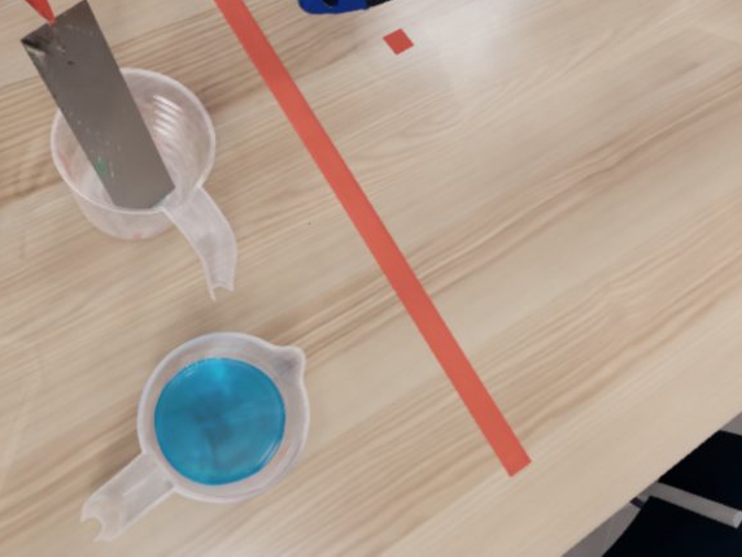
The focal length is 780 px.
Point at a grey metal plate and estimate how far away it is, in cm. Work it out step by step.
Pixel: (143, 178)
Endpoints: (62, 113), (127, 83)
Size in the image = sqrt((127 - 62)^2 + (113 - 83)^2) = 72 px
True size: about 4.5 cm
Distance from the camera = focal length * true size / size in the image = 780 * 4.5 / 72 = 48.8 cm
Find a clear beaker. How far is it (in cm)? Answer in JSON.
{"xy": [204, 401], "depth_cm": 48.5}
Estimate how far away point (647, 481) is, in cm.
57.8
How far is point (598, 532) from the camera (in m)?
1.325
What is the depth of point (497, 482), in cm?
55.1
